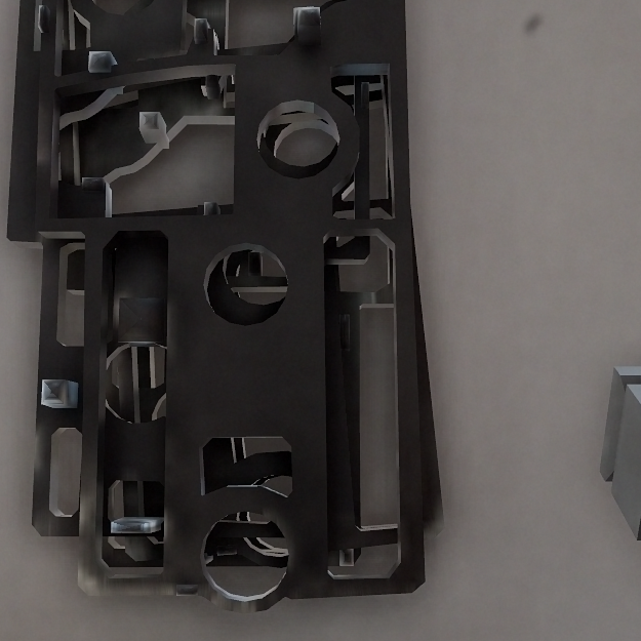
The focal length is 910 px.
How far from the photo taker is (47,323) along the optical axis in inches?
4.31

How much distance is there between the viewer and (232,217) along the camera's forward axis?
10.7cm

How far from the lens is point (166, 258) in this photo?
111mm

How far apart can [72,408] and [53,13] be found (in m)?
0.048

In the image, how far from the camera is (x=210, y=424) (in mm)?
104

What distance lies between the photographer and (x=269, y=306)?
0.375 feet

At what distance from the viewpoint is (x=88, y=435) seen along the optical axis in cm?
10.3

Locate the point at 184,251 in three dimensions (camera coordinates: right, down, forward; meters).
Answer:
(-0.016, -0.008, 0.107)

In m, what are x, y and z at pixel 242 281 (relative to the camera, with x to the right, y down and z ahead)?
(-0.010, -0.005, 0.119)

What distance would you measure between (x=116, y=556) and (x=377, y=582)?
3.4 cm

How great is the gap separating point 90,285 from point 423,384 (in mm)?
42

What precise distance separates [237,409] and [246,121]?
0.034 meters

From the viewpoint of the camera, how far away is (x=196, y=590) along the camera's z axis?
100mm

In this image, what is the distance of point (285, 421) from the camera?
4.08 inches

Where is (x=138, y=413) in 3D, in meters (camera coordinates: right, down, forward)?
(-0.023, 0.012, 0.115)

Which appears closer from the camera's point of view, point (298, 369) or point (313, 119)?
point (298, 369)

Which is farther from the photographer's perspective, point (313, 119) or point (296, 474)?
point (313, 119)

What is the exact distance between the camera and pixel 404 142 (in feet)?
0.357

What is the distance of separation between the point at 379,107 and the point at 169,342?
4.5 cm

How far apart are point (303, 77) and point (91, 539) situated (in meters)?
0.059
